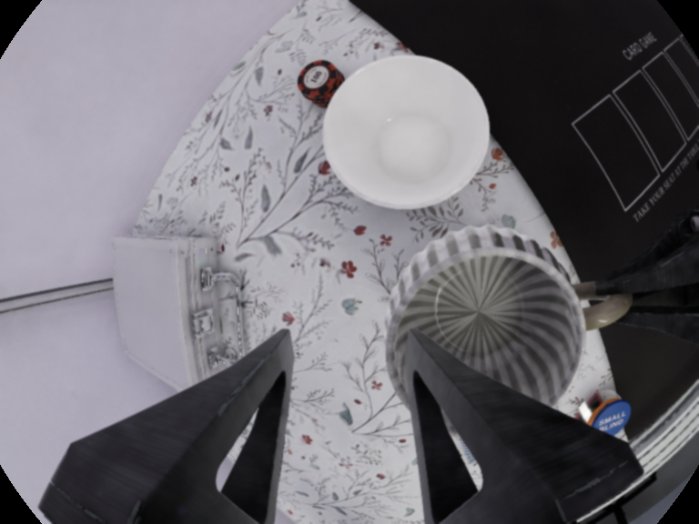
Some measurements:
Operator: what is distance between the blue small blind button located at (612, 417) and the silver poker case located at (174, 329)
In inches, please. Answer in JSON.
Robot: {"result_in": 19.1}
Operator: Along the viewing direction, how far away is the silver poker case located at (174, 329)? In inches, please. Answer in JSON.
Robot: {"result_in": 10.9}
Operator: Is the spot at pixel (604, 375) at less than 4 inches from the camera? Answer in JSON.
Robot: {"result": false}
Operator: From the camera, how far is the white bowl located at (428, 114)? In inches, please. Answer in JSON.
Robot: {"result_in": 8.5}
